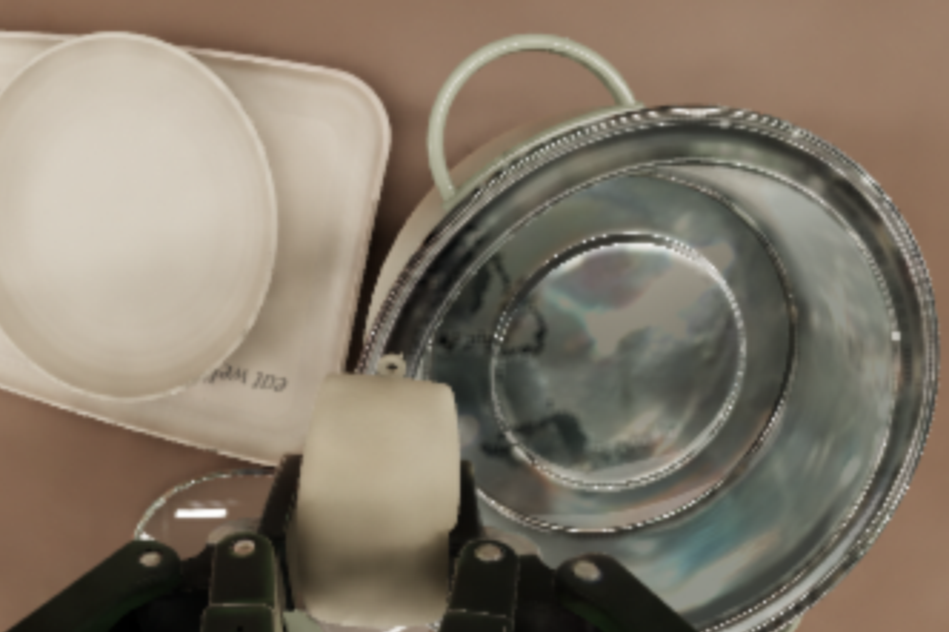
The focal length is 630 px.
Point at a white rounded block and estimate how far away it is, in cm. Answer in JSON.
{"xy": [355, 516], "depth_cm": 12.6}
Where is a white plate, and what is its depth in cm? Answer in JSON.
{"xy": [84, 267], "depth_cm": 32.8}
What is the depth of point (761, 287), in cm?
28.2
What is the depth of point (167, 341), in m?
0.336
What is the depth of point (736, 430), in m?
0.303
